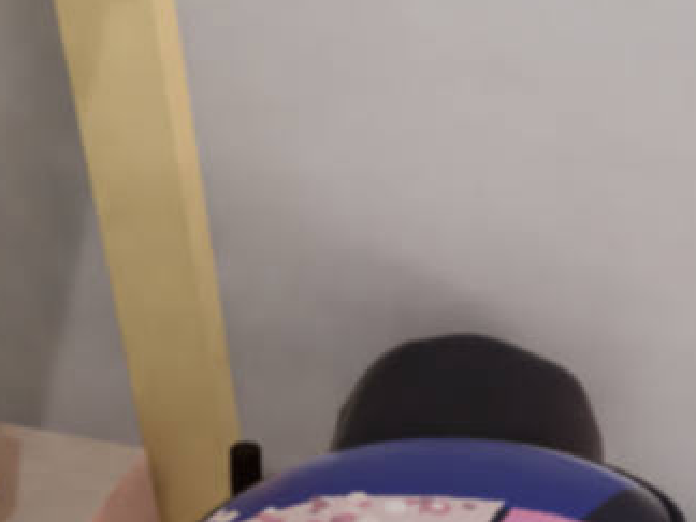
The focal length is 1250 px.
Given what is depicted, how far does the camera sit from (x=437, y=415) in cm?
52.5

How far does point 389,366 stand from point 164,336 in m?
0.133

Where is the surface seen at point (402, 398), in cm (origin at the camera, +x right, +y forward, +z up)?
(2.3, 53.5, -5.9)

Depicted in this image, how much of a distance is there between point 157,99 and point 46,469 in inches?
7.84

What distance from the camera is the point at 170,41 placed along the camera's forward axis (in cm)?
55.4

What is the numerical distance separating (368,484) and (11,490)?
242 millimetres

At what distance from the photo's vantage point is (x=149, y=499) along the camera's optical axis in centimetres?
64.7

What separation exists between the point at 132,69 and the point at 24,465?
213 millimetres

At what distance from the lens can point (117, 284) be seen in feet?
2.044

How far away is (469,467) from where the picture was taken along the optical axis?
0.455m

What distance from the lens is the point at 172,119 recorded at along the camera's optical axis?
564 millimetres

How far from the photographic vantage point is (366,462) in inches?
18.21

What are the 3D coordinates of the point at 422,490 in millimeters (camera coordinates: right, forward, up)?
(26, 441, -81)

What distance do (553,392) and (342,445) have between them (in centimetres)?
9.4

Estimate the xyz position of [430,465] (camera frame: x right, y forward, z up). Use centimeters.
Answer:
(3.0, 45.7, -7.4)

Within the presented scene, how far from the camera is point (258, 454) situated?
2.031 feet

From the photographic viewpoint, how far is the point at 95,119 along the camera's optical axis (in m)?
0.575
